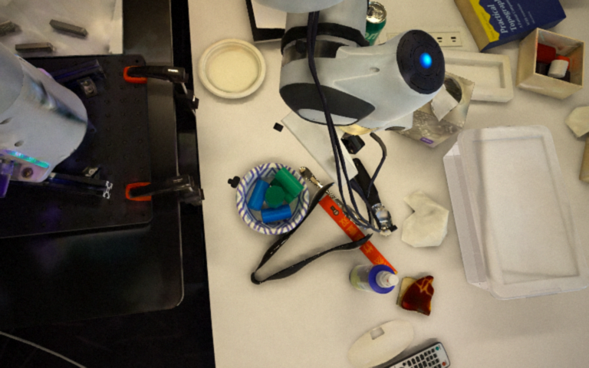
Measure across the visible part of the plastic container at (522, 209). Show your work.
Actual size: about 33.8 cm
Edges: (505, 125), (541, 296)
Apparent size = sqrt((541 - 505)^2 + (296 - 125)^2) = 175 px
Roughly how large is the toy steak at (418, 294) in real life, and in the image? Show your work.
Actual size: about 7.2 cm
Edges: (414, 310), (423, 276)
Apparent size = sqrt((423 - 414)^2 + (310 - 276)^2) = 35 px
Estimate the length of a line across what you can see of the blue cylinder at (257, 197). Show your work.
Actual size: about 6.3 cm
Edges: (253, 209), (264, 180)
Apparent size = sqrt((264 - 253)^2 + (209 - 180)^2) = 31 px
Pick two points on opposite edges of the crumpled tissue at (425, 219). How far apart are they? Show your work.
Actual size: about 11.0 cm
Edges: (424, 246), (426, 196)
Apparent size = sqrt((426 - 424)^2 + (246 - 196)^2) = 50 px
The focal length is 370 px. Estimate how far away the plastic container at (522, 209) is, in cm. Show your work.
Distance from the camera = focal length * actual size / apparent size = 370 * 33.8 / 175 = 71.5 cm
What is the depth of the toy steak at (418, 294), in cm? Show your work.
Distance from the camera = focal length * actual size / apparent size = 370 * 7.2 / 35 = 76.1 cm
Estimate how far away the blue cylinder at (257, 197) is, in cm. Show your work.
Distance from the camera = focal length * actual size / apparent size = 370 * 6.3 / 31 = 75.2 cm
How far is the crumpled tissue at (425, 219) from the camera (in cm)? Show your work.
Distance from the camera = focal length * actual size / apparent size = 370 * 11.0 / 50 = 81.4 cm
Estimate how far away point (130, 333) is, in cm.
138.3
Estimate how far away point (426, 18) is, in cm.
94.4
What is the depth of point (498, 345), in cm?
77.8
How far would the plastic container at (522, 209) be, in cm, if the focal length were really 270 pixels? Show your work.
Distance from the camera = focal length * actual size / apparent size = 270 * 33.8 / 175 = 52.1 cm
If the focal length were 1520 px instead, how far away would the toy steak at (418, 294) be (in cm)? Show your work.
Distance from the camera = focal length * actual size / apparent size = 1520 * 7.2 / 35 = 312.7 cm
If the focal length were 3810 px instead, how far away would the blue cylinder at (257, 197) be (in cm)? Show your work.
Distance from the camera = focal length * actual size / apparent size = 3810 * 6.3 / 31 = 774.3 cm
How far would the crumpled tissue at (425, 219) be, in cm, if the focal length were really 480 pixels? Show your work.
Distance from the camera = focal length * actual size / apparent size = 480 * 11.0 / 50 = 105.6 cm
